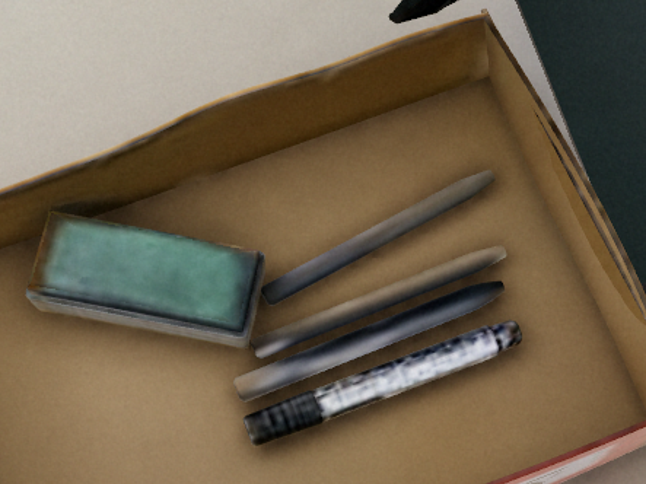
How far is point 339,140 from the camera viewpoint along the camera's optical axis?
0.670m

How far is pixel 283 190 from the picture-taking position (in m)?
0.660

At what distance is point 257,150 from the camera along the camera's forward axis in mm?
659

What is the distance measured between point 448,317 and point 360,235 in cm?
6.2

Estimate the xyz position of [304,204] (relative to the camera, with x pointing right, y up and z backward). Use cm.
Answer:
(-1.0, 1.9, -65.7)

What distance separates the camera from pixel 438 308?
0.621 meters

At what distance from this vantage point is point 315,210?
25.80 inches

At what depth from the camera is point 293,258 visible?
2.119ft

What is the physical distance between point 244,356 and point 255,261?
5.1cm

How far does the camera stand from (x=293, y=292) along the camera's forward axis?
2.070 ft

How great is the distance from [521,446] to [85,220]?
243 millimetres

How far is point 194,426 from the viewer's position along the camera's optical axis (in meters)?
0.614

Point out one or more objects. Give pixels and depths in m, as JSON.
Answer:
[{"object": "green whiteboard eraser", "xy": [210, 283], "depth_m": 0.607}, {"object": "pen", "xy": [274, 372], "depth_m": 0.610}, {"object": "long dark grey pencil", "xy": [350, 255], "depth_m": 0.635}, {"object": "white marker", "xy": [476, 341], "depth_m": 0.611}]

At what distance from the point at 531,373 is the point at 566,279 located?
56mm

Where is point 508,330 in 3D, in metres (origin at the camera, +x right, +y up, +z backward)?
(0.093, -0.044, -0.614)
